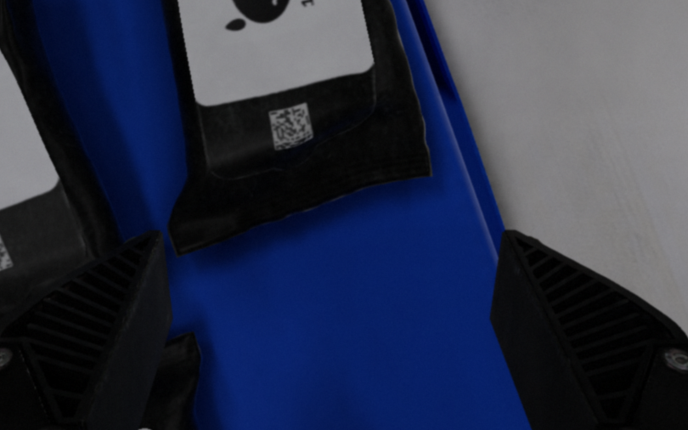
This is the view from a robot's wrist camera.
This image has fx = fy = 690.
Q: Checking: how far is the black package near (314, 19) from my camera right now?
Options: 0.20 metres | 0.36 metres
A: 0.20 metres
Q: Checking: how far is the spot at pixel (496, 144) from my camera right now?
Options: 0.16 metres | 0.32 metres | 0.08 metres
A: 0.32 metres
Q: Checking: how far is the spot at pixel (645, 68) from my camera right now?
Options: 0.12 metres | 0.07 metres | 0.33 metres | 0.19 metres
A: 0.33 metres
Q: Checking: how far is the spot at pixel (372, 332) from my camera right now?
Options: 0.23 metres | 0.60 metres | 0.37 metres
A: 0.23 metres
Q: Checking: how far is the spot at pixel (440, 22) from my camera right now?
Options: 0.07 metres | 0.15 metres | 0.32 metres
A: 0.32 metres
